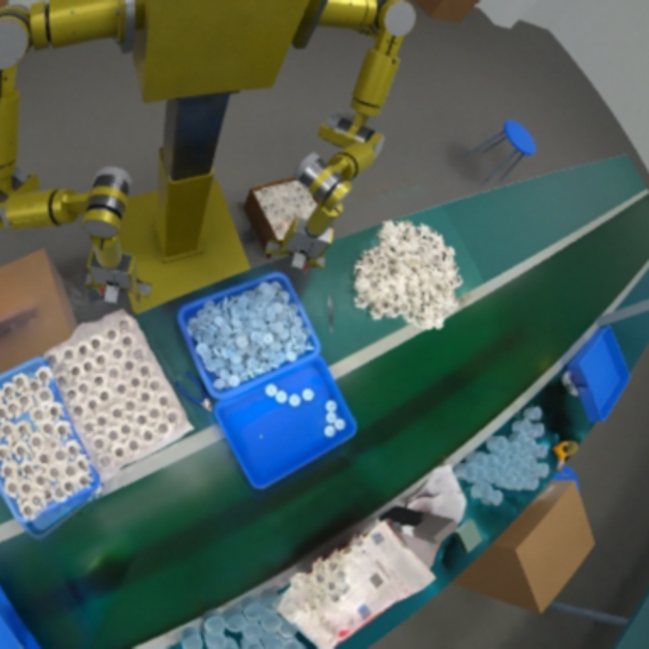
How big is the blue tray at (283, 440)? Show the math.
Real size ≈ 33.3 cm
Opposite edges: (231, 449), (341, 394)
Size in the image = √((341 - 231)² + (449 - 394)²) = 123 px
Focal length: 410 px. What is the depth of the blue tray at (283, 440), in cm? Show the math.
Distance from the camera = focal length · real size / size in the image = 410 · 33.3 / 123 = 111.0 cm
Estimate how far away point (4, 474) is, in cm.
69.8
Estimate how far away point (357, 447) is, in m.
1.124
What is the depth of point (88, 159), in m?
1.772
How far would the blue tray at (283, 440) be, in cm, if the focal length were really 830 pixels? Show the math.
Distance from the camera = focal length · real size / size in the image = 830 · 33.3 / 123 = 224.7 cm
